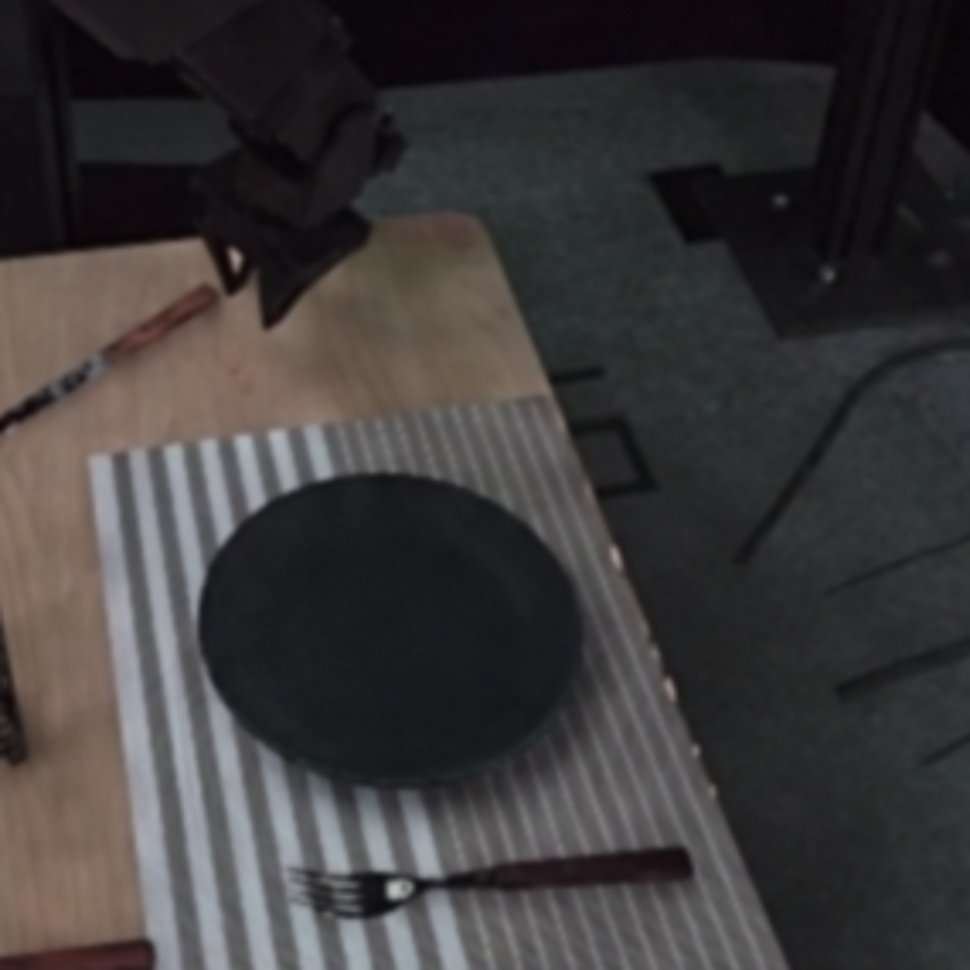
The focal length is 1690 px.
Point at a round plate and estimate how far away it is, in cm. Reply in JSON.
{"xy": [413, 648], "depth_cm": 94.1}
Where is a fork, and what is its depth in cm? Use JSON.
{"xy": [597, 866], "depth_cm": 83.4}
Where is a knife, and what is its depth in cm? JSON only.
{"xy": [79, 376], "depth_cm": 111.6}
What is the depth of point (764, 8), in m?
2.079
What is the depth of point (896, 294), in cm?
204.1
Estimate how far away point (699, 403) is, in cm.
193.2
